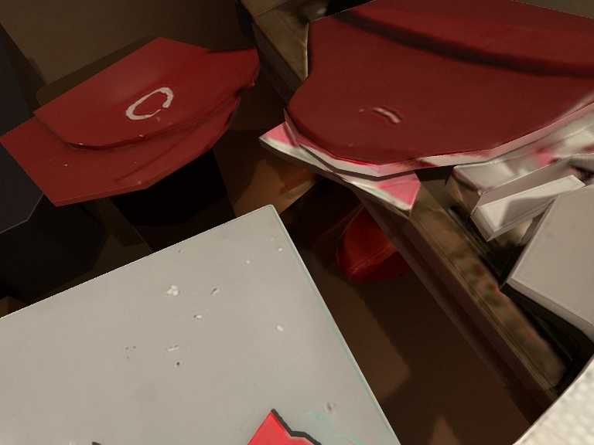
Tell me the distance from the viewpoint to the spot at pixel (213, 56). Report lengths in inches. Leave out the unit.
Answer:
26
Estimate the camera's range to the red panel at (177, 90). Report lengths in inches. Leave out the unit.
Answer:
25
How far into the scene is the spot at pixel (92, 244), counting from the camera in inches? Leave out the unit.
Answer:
37
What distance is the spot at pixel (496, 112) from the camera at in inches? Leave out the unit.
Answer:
13
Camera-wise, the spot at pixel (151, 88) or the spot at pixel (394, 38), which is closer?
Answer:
spot at pixel (394, 38)
